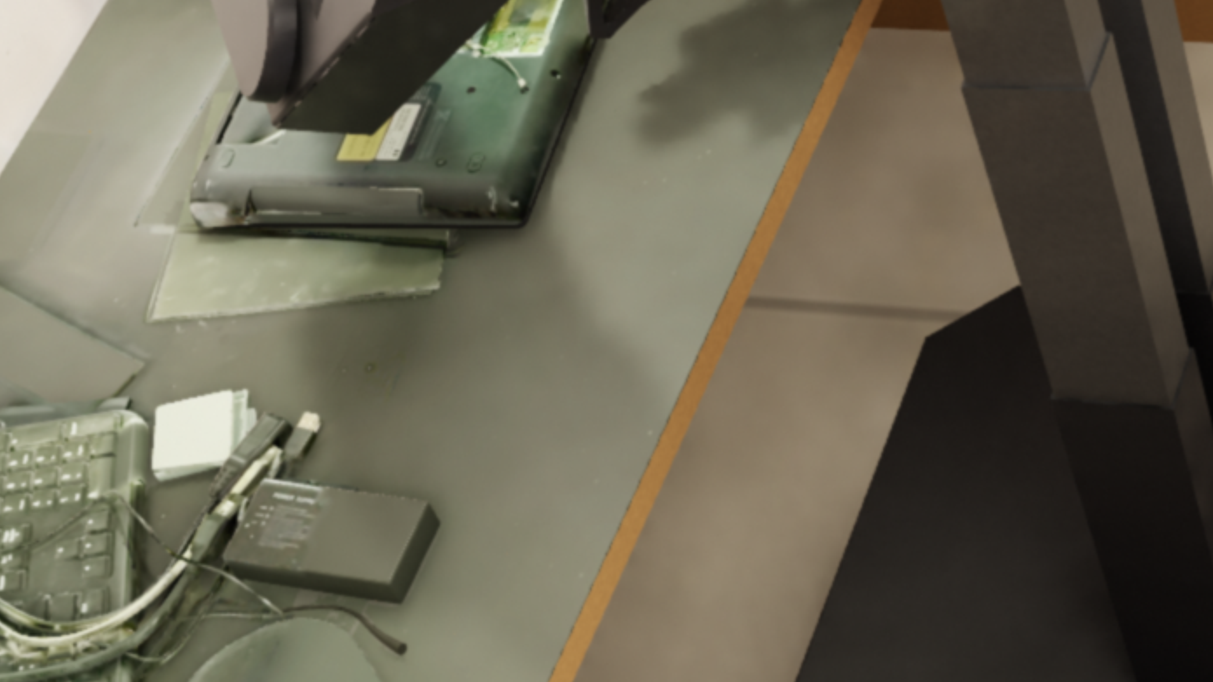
the black rectangular box seen at 301,550 width, estimated (m): 0.07
the grey-green flat sheet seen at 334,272 depth (m): 1.95
